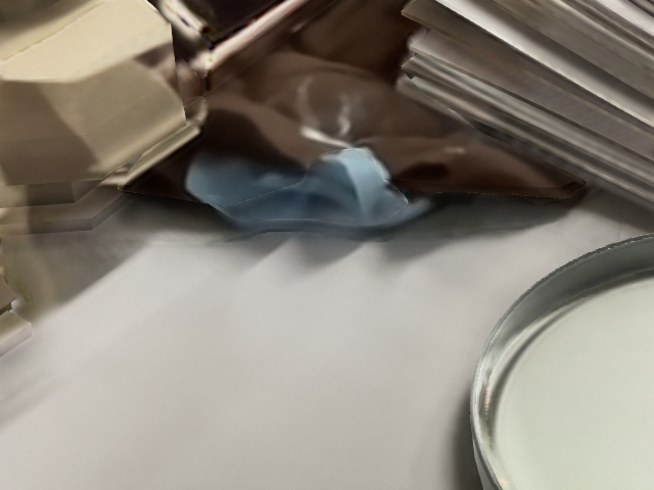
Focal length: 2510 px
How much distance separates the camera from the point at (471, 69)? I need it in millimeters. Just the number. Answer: 723
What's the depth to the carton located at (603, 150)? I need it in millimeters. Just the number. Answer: 702
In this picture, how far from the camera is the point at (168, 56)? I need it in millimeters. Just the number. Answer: 641
